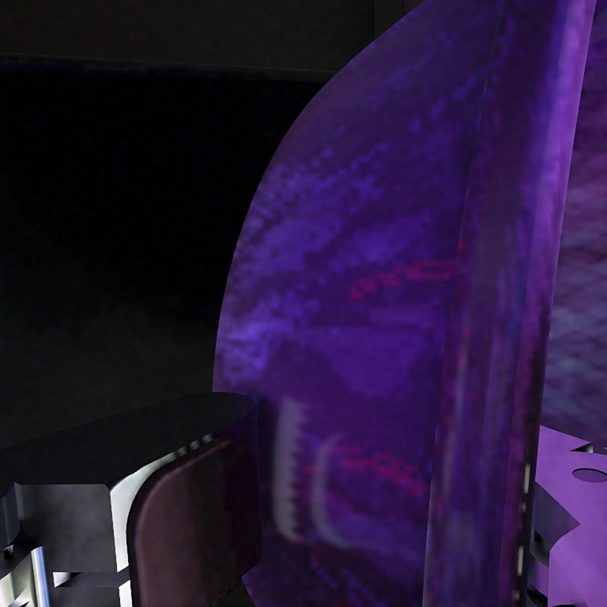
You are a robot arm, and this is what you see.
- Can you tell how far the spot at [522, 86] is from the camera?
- 75 mm
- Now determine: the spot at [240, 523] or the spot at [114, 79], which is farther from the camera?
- The spot at [114, 79]
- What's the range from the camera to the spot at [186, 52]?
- 1394 mm
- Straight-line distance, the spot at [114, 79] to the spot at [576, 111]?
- 283 mm
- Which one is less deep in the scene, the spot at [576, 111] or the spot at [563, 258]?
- The spot at [576, 111]
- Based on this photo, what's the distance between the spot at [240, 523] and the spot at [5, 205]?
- 206 mm
